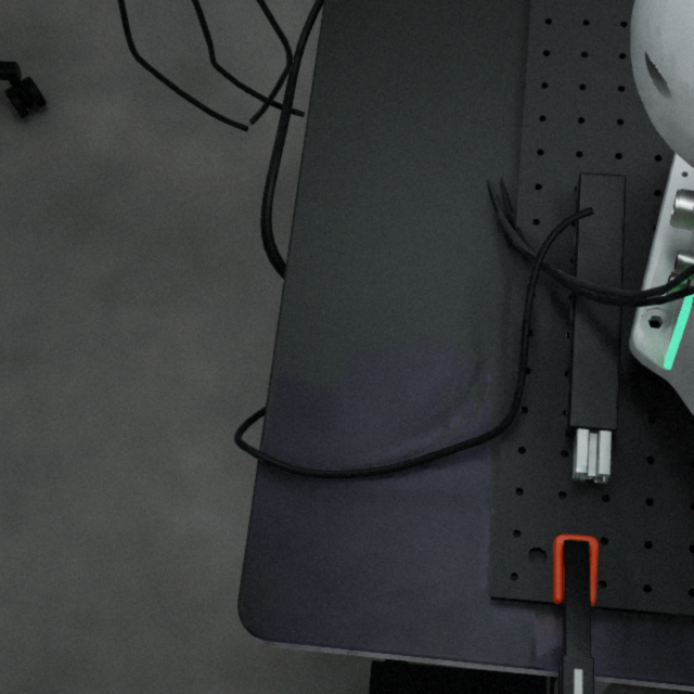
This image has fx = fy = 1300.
How far is the clamp located at column 581, row 558 from where the picture was taken? Measure in mm.
Answer: 745 millimetres
I need to know: is point column 656, row 7 over 700 millimetres from the camera? Answer yes or no.
Answer: no
Compare the depth of point column 449, row 95 and point column 38, row 515; which is closer to the camera?
Answer: point column 449, row 95
Is point column 493, row 659 more distant from the camera than 400 millimetres? Answer yes or no.
Answer: yes
distance camera point column 79, row 578
Measure in mm.
Answer: 1800 millimetres
Could you estimate how far point column 566, row 667 is from the camera? Measure in mm.
Answer: 707 millimetres
